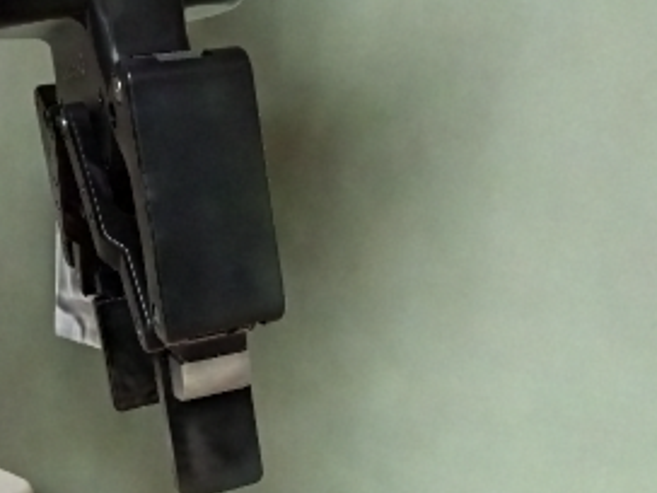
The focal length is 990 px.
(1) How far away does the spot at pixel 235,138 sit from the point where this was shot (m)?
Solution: 0.208
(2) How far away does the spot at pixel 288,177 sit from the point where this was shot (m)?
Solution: 0.411
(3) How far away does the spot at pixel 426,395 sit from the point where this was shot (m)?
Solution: 0.359
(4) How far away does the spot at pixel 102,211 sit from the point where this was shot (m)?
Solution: 0.236
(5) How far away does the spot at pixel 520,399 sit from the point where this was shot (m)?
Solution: 0.330
